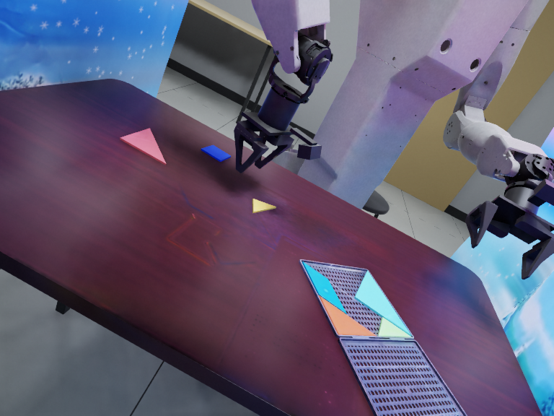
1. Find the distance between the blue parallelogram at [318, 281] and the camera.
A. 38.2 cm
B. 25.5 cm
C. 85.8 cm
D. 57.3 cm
D. 57.3 cm
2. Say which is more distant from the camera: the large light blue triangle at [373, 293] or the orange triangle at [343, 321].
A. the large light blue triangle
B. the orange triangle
A. the large light blue triangle
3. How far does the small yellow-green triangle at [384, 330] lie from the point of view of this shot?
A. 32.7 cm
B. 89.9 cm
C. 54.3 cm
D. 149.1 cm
C. 54.3 cm
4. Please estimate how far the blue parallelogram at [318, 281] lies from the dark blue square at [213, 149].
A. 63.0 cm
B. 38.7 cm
B. 38.7 cm
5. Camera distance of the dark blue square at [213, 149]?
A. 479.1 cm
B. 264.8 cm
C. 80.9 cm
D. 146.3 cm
C. 80.9 cm
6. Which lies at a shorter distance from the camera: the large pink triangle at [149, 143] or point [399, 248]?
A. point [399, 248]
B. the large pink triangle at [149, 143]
B. the large pink triangle at [149, 143]
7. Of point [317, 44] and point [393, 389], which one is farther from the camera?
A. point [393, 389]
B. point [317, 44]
B. point [317, 44]
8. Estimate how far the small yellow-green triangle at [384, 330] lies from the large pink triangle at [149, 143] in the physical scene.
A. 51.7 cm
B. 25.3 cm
A. 51.7 cm
